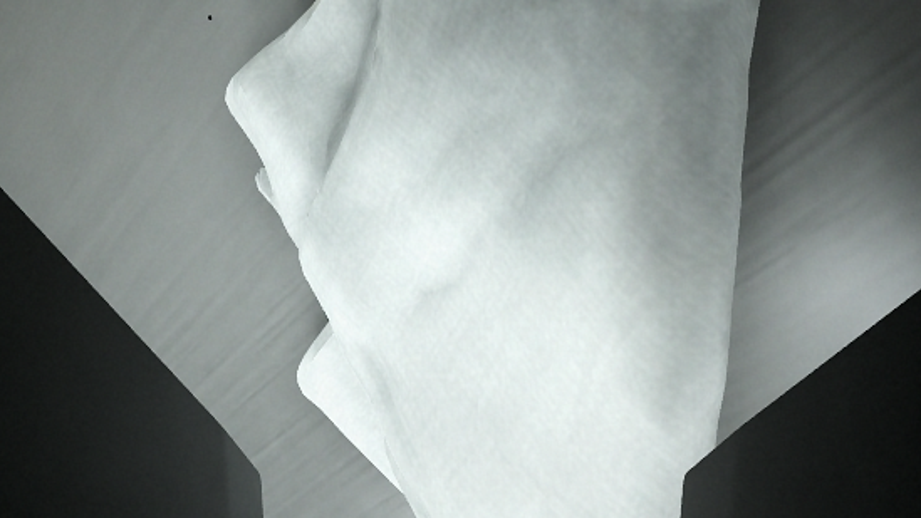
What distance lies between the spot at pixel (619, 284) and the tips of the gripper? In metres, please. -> Distance from the claw tips to the spot at pixel (619, 284) is estimated at 0.046 m.
